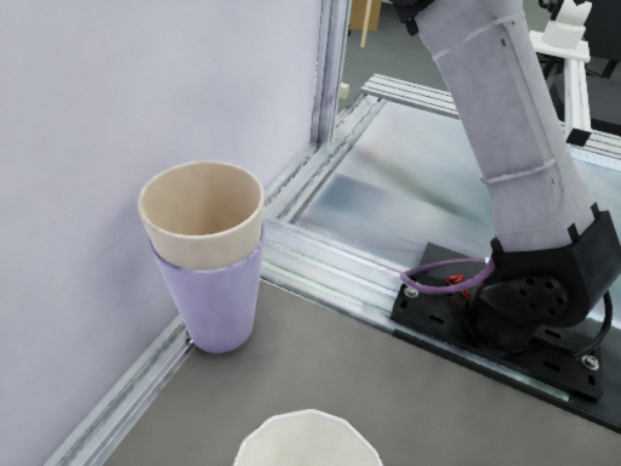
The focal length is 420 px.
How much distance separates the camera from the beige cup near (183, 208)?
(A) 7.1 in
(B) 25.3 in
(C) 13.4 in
C
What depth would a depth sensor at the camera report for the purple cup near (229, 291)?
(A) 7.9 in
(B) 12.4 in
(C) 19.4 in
B
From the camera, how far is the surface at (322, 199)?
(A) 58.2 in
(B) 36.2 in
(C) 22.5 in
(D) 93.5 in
C
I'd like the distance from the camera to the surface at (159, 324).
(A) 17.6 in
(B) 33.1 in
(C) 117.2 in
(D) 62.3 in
A
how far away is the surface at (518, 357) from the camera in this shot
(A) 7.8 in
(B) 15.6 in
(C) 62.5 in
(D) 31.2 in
B
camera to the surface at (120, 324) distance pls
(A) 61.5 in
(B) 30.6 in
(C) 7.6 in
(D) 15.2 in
D
